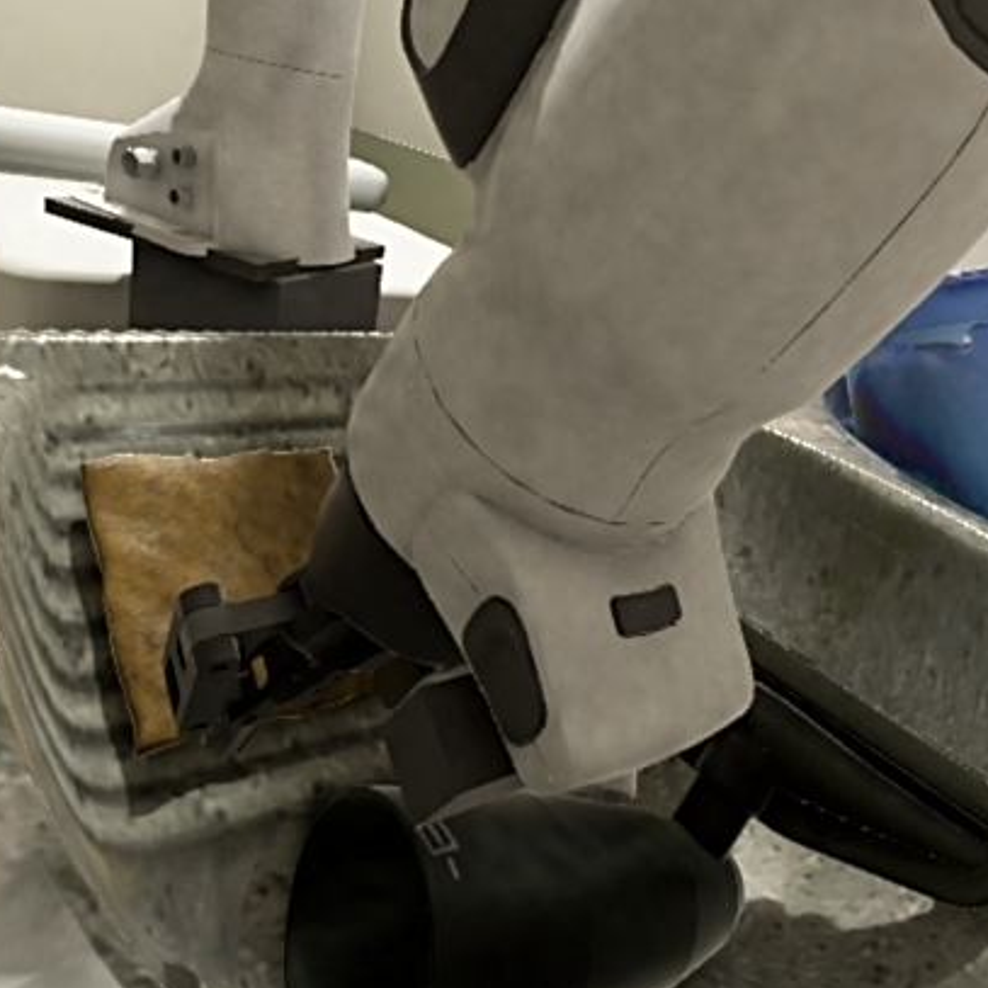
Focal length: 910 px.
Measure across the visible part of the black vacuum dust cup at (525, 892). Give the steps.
Actual size ~ 17.6 cm
Edges: (284, 984), (687, 832)
Size in the image = sqrt((687 - 284)**2 + (984 - 832)**2) = 431 px
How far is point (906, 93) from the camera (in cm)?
13.3
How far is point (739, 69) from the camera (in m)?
0.137
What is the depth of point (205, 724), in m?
0.290
